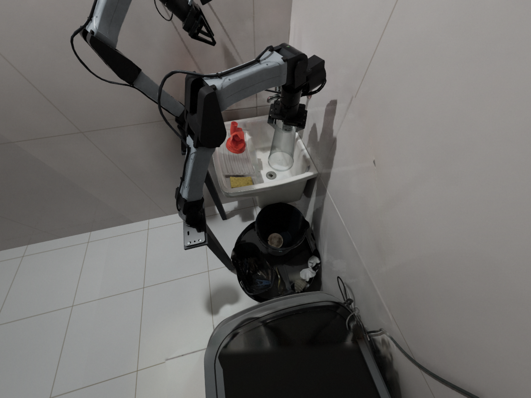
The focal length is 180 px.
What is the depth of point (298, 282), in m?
0.945
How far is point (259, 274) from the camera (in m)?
1.024
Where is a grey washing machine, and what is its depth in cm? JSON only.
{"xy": [301, 304], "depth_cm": 59.3}
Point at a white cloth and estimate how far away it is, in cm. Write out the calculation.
Position in the image: (305, 272)
Endpoints: (303, 279), (318, 258)
Apparent size = sqrt((318 - 303)**2 + (279 - 258)**2) = 26 px
Actual size ~ 13.5 cm
Distance from the camera = focal length * actual size / apparent size = 180 * 13.5 / 26 = 93.5 cm
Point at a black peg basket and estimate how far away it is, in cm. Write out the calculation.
Position in the image: (249, 288)
Endpoints: (236, 245), (266, 290)
Apparent size = sqrt((266 - 236)**2 + (290 - 245)**2) = 54 px
Actual size ~ 28.9 cm
Distance from the camera = focal length * actual size / apparent size = 180 * 28.9 / 54 = 96.3 cm
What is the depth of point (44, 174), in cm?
105.9
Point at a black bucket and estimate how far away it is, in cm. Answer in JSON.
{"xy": [293, 224], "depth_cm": 106.1}
